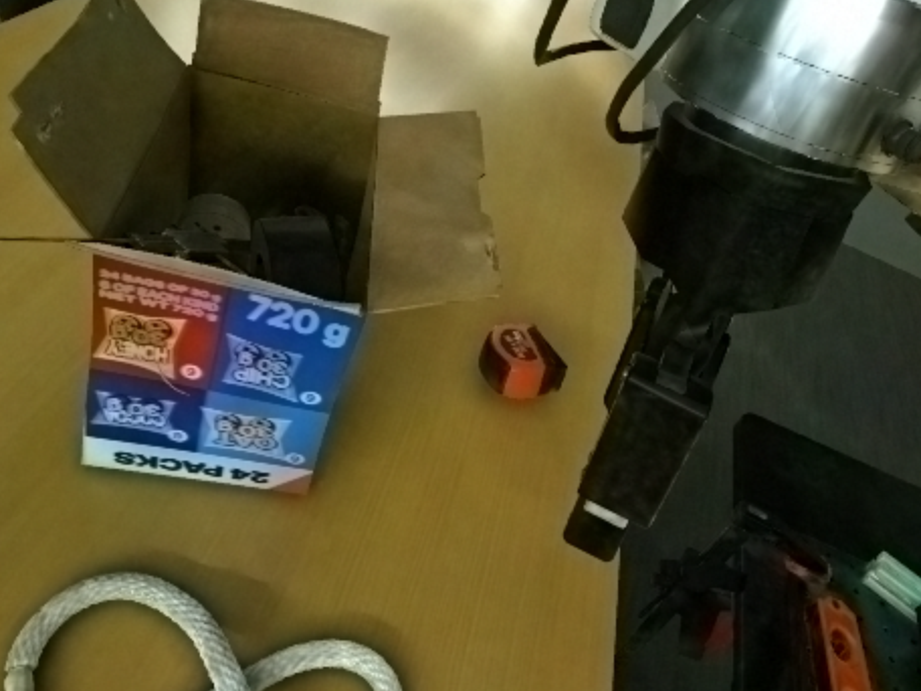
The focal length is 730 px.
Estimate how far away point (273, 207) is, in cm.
70.5
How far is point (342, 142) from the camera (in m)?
0.66
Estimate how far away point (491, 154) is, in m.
1.12
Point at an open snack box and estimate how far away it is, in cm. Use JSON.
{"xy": [261, 384], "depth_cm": 51.6}
